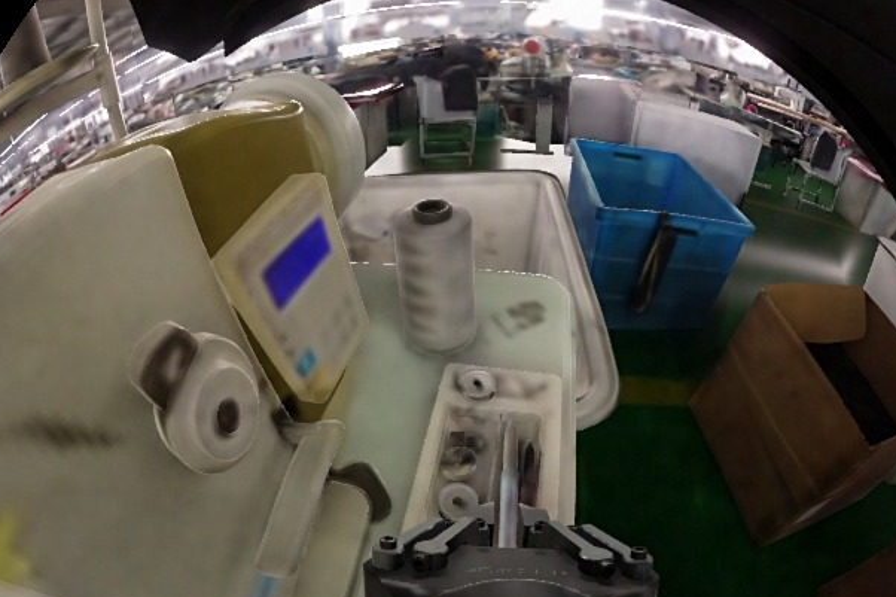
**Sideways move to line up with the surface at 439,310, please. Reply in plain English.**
Estimate: 4.6 cm left.

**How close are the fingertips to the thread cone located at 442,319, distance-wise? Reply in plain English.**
My estimate: 14.2 cm.

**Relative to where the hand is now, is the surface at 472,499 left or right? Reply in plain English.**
Looks like left.

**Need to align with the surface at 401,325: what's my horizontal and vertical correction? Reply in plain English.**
Move the gripper 9.0 cm left and 12.5 cm up.

